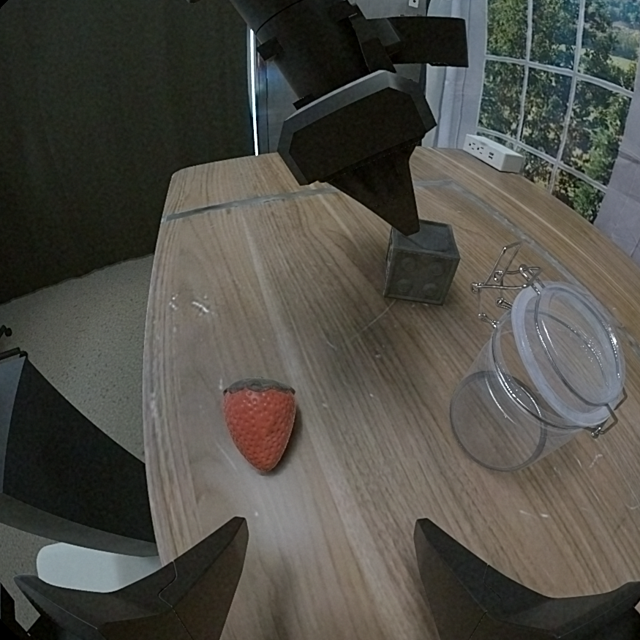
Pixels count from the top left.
The red strawberry is located 0.080 m from the end effector's fingertips.
Looking down the gripper's axis, the fingertips are behind pixel (80,452) by 0.150 m.
Among the clear hinged jar and the dark grey block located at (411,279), the end effector's fingertips are closer to the clear hinged jar.
For the fingertips to be even with pixel (395,278), the arm must advance 0.171 m.
Depth-wise, along the approach, pixel (301,1) lies in front of the fingers by 0.028 m.
Aligning the TCP with pixel (395,278) requires a shift to the right.
In the left-right direction, pixel (301,1) is displaced from the claw by 0.016 m to the left.
Measured sideways from the fingers, the position of pixel (80,452) is 0.291 m to the left.
